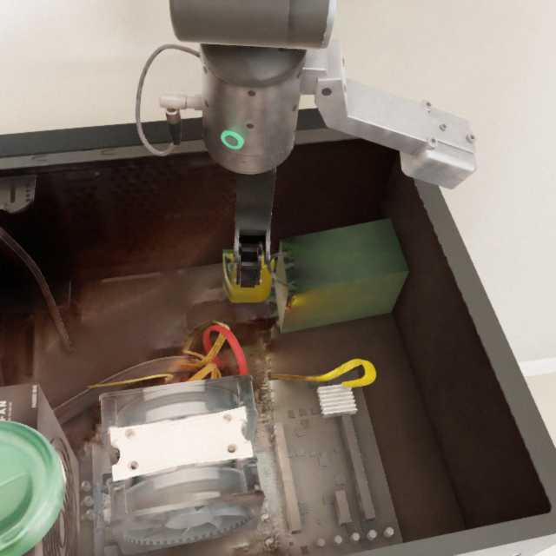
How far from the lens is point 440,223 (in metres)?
0.498

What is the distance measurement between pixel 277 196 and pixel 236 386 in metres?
0.212

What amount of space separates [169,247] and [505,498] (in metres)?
0.363

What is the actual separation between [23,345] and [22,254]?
97 mm

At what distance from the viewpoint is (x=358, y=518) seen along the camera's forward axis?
52.8 cm

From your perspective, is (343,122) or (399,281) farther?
(399,281)

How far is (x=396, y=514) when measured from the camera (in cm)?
54.0

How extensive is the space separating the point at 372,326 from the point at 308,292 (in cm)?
9.8

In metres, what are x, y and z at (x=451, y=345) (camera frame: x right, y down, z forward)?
(0.139, 0.054, 0.525)

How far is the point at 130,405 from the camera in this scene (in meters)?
0.443

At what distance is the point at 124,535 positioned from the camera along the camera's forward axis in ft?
1.410

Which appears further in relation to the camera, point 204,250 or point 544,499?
point 204,250

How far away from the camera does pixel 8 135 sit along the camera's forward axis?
1.682ft

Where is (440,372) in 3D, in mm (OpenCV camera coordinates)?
(137, 80, 553)

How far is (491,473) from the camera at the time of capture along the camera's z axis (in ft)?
1.586

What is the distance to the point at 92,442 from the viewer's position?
54.4cm

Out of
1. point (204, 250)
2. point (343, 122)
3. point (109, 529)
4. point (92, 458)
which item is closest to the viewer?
point (343, 122)
